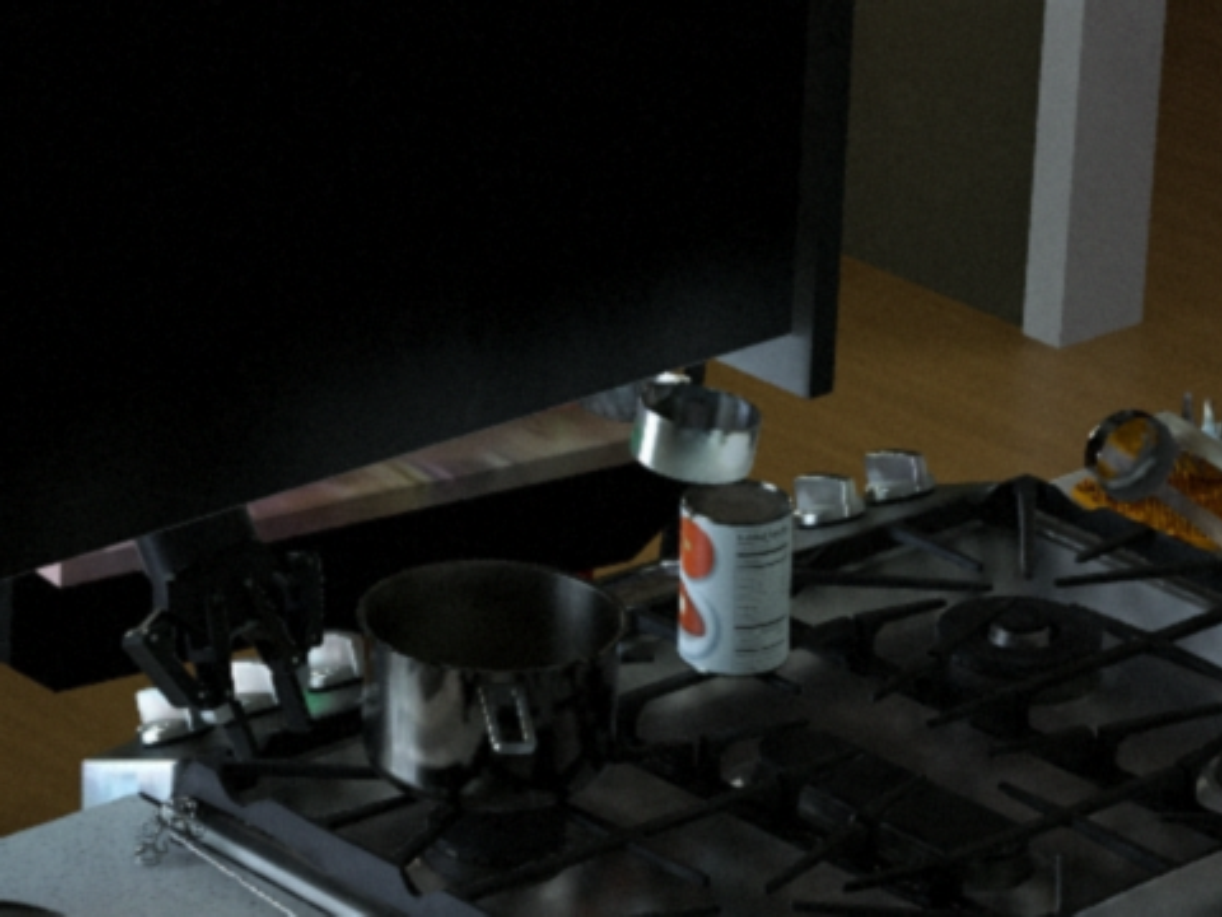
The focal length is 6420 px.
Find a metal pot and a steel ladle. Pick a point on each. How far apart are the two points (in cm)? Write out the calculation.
Metal pot: pixel (500, 694), depth ≈ 395.9 cm
Steel ladle: pixel (1129, 464), depth ≈ 463.5 cm
Offset in the image plane ≈ 44.4 cm
Depth offset = 463.5 − 395.9 = 67.6 cm
Distance = √(offset in the image plane² + depth offset²) = √(44.4² + 67.6²) = 80.9 cm
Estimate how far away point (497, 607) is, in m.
4.114
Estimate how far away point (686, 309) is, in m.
3.379
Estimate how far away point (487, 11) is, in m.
3.206
